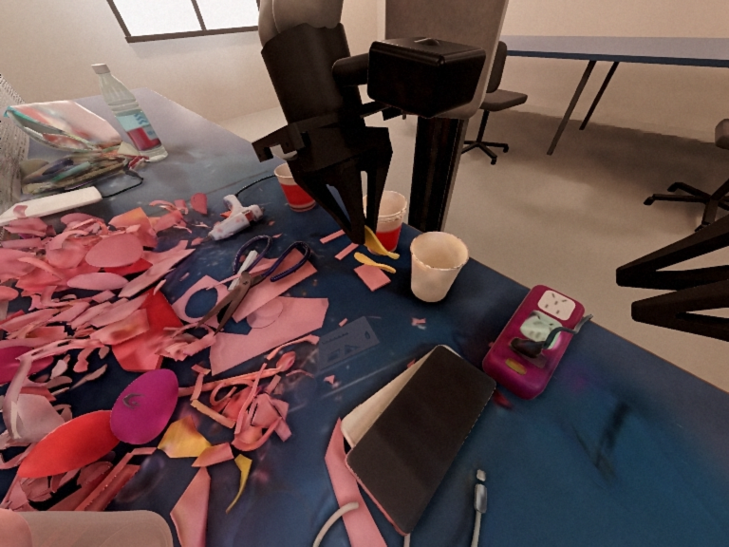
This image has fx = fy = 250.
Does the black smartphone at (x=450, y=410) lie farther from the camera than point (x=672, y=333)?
no

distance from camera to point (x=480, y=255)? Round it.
around 58 inches

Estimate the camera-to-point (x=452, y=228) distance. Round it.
around 66 inches

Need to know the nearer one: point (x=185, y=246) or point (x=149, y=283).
point (x=149, y=283)

